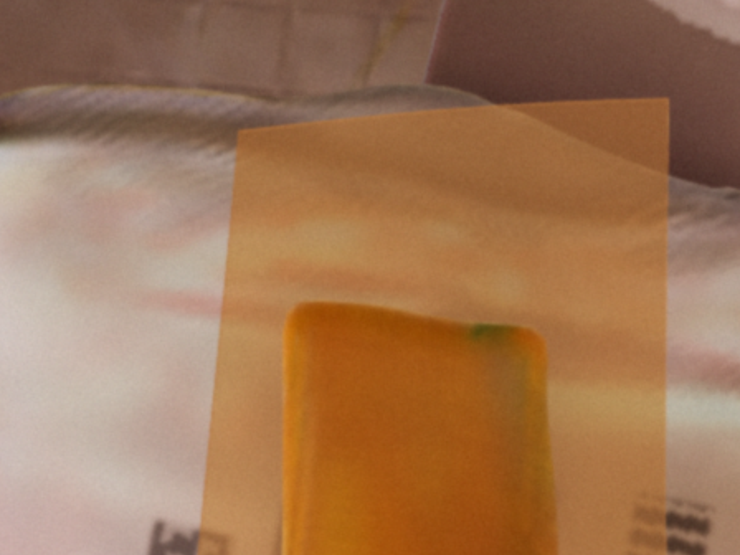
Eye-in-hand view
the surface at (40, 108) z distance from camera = 18.9 cm
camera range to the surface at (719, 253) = 15.9 cm
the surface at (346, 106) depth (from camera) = 18.7 cm
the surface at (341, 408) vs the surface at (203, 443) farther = the surface at (203, 443)
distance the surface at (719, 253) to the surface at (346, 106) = 7.3 cm
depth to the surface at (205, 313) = 17.2 cm
